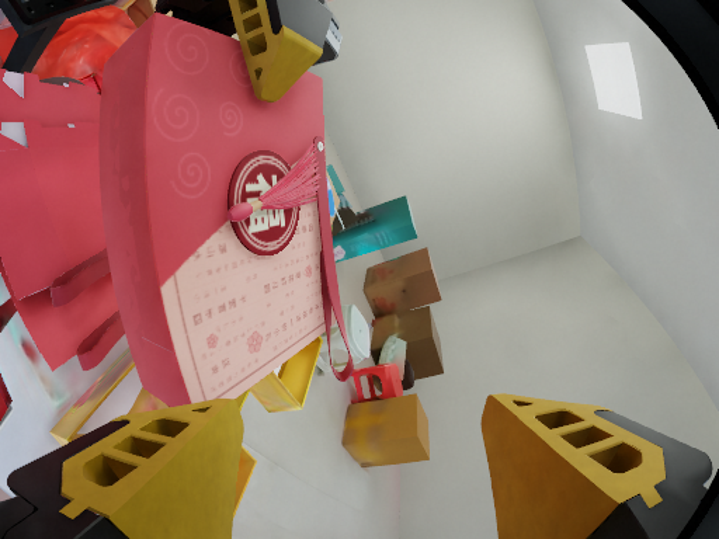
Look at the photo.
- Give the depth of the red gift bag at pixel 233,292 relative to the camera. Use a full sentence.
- The red gift bag at pixel 233,292 sits 138 millimeters from the camera.
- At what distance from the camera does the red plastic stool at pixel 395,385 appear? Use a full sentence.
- Judging by eye, the red plastic stool at pixel 395,385 is 1877 millimeters from the camera.
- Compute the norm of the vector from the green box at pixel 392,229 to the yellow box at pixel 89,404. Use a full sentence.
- Measured in 3D, the distance from the green box at pixel 392,229 to the yellow box at pixel 89,404 is 1974 millimeters.
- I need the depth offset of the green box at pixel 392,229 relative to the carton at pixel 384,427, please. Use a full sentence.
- Relative to the carton at pixel 384,427, the green box at pixel 392,229 is further back by 488 millimeters.
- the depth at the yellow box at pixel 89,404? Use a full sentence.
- The scene depth at the yellow box at pixel 89,404 is 156 millimeters.
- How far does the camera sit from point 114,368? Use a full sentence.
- The depth of point 114,368 is 202 millimeters.
